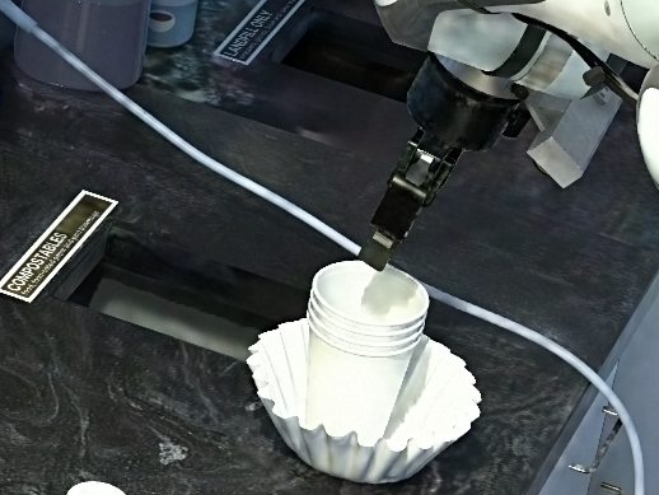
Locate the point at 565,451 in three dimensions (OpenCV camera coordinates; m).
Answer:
(0.190, 0.164, 3.151)

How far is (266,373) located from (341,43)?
0.702 meters

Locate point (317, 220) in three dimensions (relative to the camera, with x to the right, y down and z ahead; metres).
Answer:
(-0.010, -0.022, 3.183)

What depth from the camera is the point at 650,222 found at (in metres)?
3.349

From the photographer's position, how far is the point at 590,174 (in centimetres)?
340.2

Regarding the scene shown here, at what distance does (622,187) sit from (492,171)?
0.376ft

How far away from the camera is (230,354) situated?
3.238m

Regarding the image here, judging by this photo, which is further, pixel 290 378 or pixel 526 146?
pixel 526 146

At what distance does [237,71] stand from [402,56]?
0.641 ft

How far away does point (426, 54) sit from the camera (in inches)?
140.63

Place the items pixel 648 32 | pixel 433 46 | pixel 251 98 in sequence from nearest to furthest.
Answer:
pixel 648 32
pixel 433 46
pixel 251 98

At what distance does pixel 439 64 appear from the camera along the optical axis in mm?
2786

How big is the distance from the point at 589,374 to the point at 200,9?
0.633 metres

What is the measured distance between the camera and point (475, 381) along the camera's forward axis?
297.0 cm

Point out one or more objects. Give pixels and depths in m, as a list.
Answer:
- white cable [159, 126]: 3.207 m

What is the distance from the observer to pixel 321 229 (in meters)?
3.181

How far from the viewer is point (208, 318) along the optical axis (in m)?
3.235

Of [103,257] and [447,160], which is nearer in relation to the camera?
[447,160]
